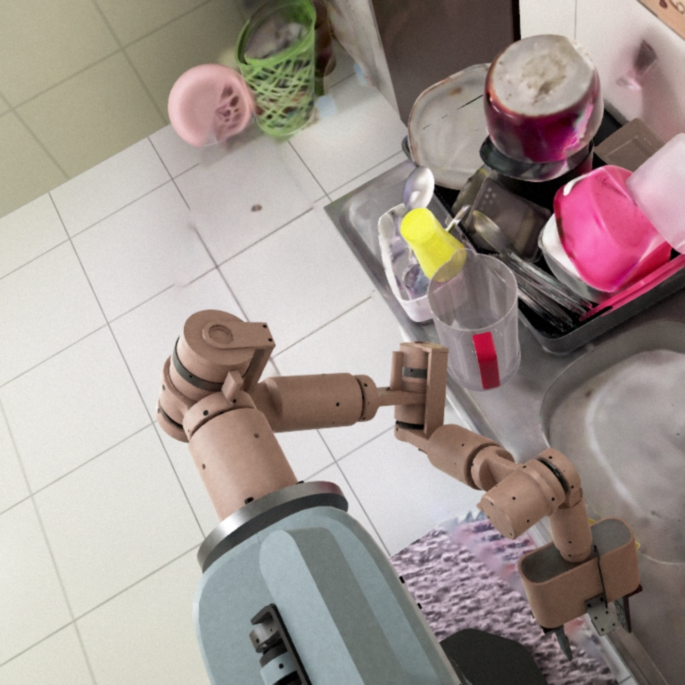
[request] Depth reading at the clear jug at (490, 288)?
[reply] roughly 1.32m
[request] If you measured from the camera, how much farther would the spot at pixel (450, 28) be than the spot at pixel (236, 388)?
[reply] roughly 1.09m
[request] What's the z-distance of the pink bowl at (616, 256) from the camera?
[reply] roughly 1.20m
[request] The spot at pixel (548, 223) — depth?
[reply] roughly 1.31m
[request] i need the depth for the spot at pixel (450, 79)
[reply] roughly 1.48m
